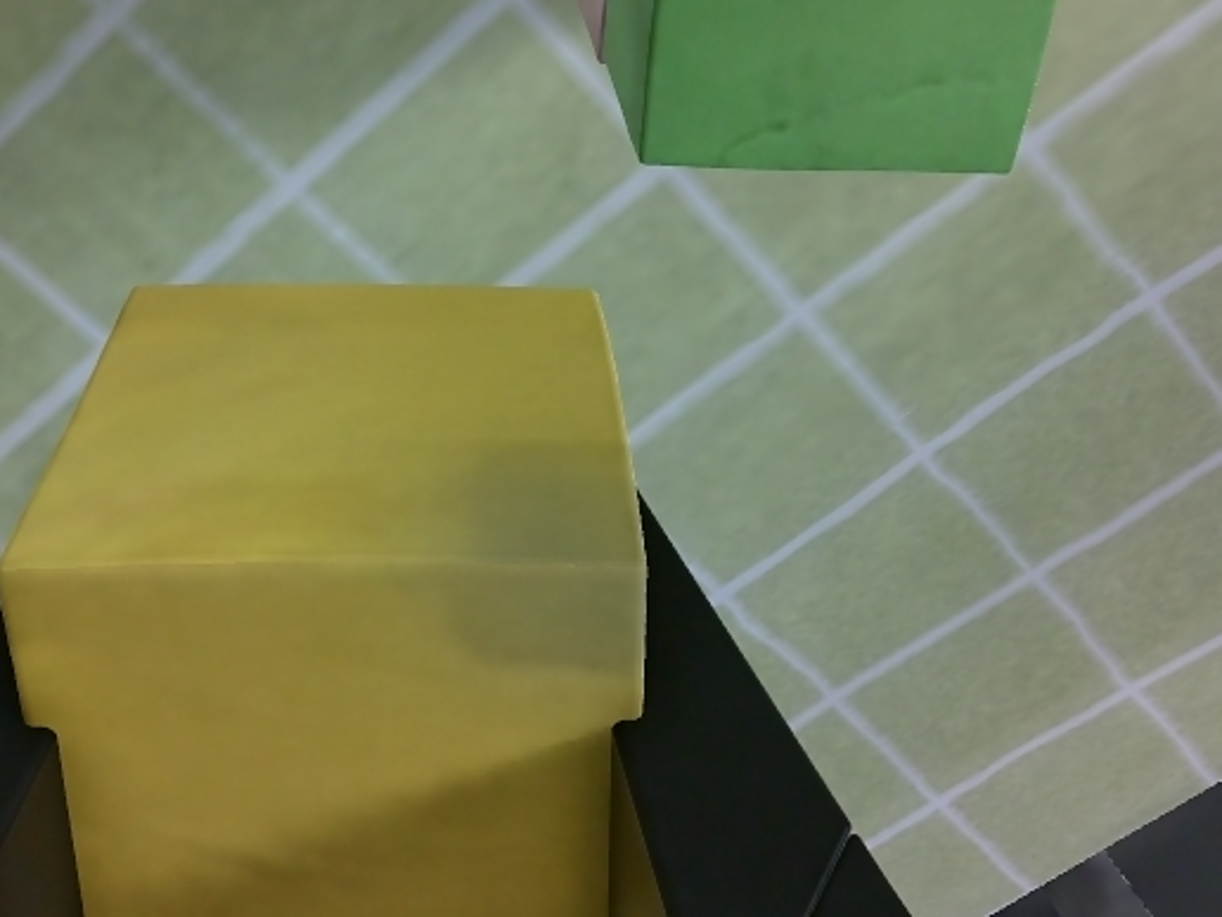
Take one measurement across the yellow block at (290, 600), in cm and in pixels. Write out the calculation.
True span ≈ 3.4 cm
Endpoints: (0, 600), (646, 600)
Span in the image = 646 - 0 = 646 px
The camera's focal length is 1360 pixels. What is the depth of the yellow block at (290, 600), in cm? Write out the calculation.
Distance from the camera = focal length * true span / span in the image = 1360 * 3.4 / 646 = 7.2 cm
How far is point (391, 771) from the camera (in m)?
0.077
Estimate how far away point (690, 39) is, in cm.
11.4
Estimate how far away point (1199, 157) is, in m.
0.226
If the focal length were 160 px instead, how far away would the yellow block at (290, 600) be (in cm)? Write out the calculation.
Distance from the camera = focal length * true span / span in the image = 160 * 3.4 / 646 = 0.8 cm
